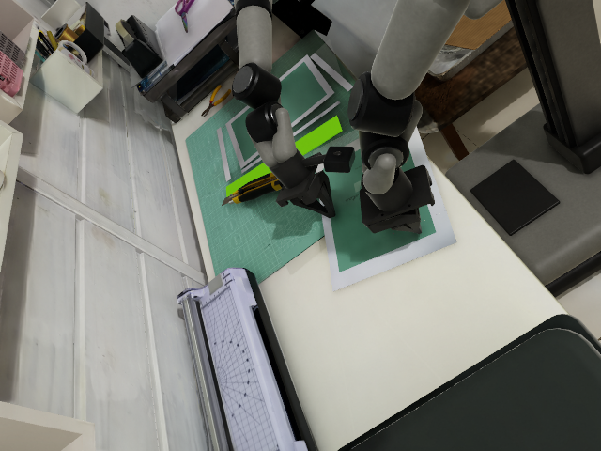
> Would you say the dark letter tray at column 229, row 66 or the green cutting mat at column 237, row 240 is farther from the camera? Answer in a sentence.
It's the dark letter tray.
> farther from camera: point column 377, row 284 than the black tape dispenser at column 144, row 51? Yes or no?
No
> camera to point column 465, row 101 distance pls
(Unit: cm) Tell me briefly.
Somewhere near 149.9 cm.
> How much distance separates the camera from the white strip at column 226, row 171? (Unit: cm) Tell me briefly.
Estimated at 112.4 cm.
